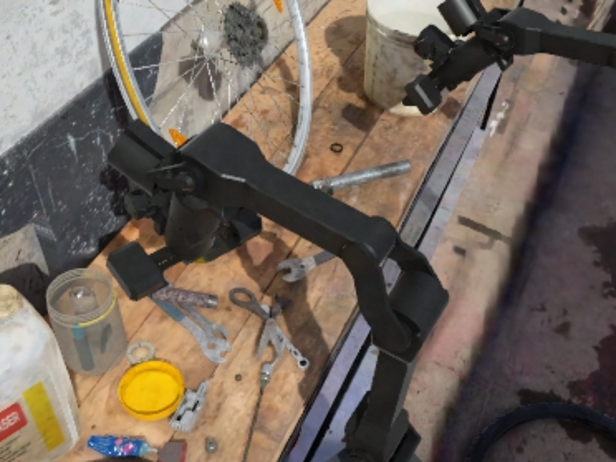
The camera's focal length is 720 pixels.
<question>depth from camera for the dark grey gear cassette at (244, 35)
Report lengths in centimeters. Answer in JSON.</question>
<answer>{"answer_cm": 117.8}</answer>
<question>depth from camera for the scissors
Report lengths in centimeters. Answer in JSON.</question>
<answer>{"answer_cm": 114.5}</answer>
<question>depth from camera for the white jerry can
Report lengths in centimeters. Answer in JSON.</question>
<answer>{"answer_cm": 83.0}</answer>
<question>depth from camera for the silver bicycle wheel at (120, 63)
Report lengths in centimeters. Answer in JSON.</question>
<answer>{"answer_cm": 98.5}</answer>
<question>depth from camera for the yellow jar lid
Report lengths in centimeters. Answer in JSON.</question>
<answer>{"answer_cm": 105.5}</answer>
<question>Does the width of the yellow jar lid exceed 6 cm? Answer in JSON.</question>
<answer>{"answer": true}</answer>
